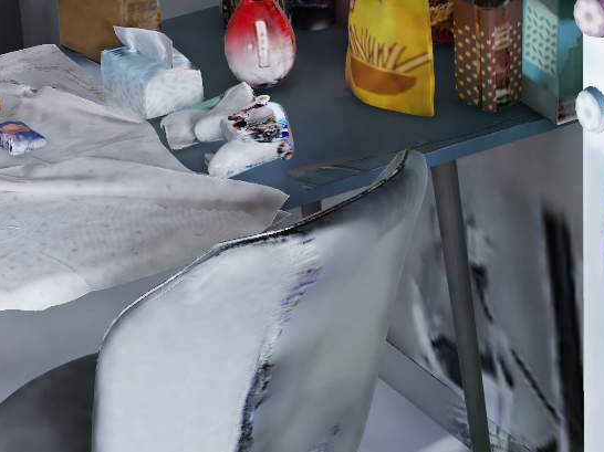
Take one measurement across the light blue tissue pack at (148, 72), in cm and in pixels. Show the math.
Real size: about 11.1 cm
Endpoints: (119, 102), (174, 47)
Size in the image = sqrt((174 - 119)^2 + (102 - 47)^2) = 78 px
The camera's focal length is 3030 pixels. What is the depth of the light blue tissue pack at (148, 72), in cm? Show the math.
Depth = focal length * real size / size in the image = 3030 * 11.1 / 78 = 431.2 cm
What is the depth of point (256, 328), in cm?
357.3
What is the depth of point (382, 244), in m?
3.63
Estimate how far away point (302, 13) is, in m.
4.38
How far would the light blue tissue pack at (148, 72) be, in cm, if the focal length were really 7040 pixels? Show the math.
Depth = focal length * real size / size in the image = 7040 * 11.1 / 78 = 1001.8 cm
